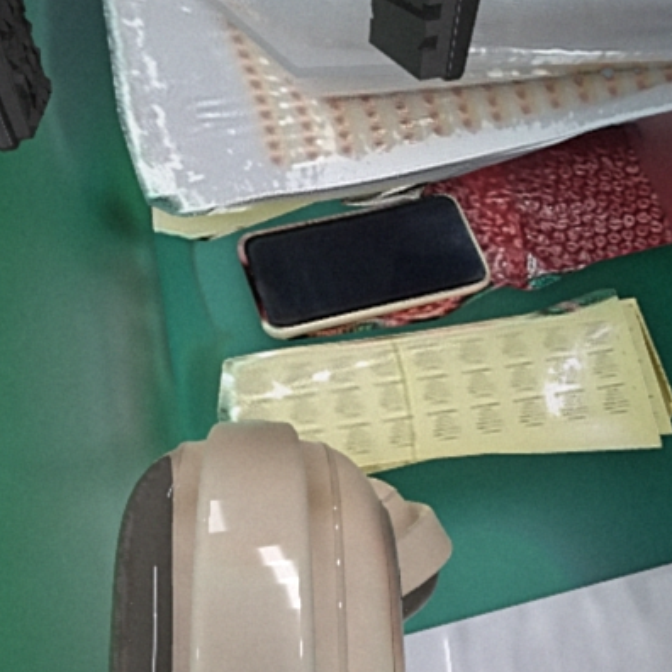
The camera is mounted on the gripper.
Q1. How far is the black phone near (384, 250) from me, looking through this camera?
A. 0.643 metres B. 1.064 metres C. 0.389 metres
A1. C.

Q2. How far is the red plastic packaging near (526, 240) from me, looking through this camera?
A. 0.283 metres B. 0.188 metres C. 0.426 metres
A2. C.

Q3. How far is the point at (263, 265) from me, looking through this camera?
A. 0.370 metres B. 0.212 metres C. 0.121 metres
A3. A.

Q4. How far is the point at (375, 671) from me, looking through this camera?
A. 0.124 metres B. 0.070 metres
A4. A.

